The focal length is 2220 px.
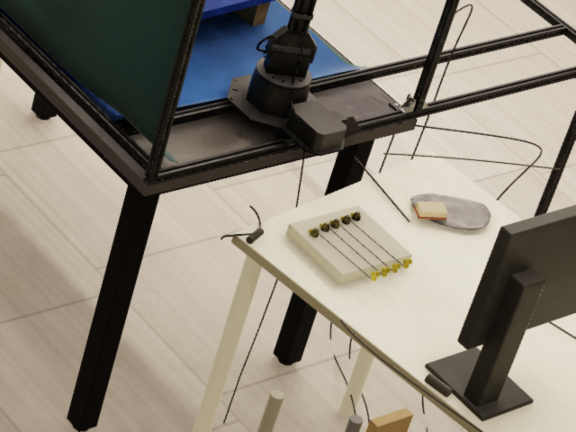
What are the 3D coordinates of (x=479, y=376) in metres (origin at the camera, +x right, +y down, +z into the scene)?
(0.357, 0.299, 4.140)

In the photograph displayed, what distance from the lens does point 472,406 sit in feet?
13.654

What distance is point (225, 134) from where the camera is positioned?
4.686 m

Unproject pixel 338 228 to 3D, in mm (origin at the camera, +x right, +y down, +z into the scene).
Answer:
(103, 25, 4494)

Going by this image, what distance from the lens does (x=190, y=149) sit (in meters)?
4.605

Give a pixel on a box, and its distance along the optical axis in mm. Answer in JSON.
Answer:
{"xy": [344, 241], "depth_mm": 4447}

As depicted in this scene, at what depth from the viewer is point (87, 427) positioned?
4922mm

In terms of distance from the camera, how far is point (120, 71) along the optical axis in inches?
176.90

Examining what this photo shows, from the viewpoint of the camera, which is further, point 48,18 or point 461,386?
point 48,18

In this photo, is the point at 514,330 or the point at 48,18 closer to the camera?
the point at 514,330

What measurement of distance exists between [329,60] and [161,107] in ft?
2.400

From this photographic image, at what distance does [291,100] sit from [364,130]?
23.2 centimetres

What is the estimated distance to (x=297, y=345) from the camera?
526.7 centimetres

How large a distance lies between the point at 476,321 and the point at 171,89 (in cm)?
77.7

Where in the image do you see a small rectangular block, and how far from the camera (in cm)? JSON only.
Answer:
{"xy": [422, 211], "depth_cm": 462.3}

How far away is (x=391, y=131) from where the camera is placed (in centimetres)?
490.0

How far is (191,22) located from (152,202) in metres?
0.487

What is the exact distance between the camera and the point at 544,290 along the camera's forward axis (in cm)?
414.1

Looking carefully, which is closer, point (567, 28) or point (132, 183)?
point (132, 183)
